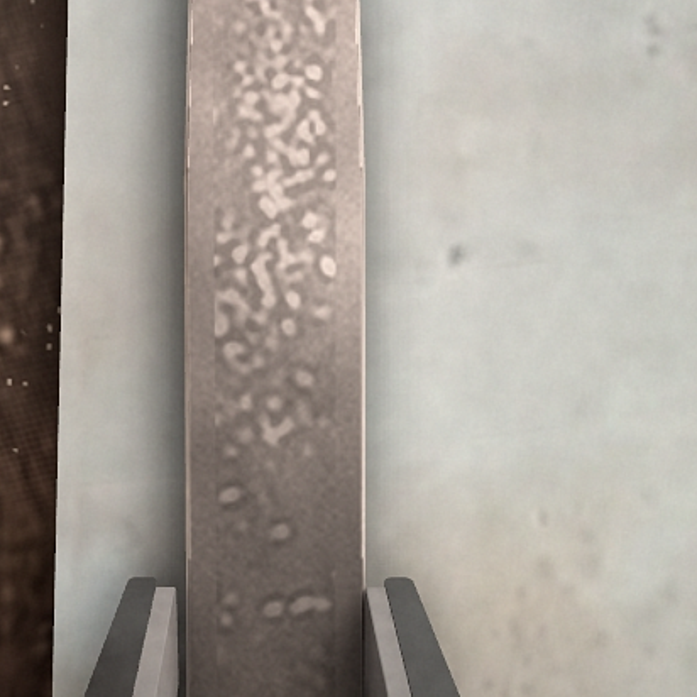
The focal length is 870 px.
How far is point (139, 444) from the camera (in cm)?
14.4
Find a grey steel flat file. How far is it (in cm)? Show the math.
Location: (300, 361)
Edge pixels: (184, 290), (364, 290)
Span in the image = 364 - 184 = 180 px
Physical span ≈ 2.7 cm
Distance from the camera = focal length · physical span / span in the image = 870 · 2.7 / 180 = 13.1 cm
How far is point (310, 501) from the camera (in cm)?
13.1
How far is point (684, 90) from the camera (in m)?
0.145
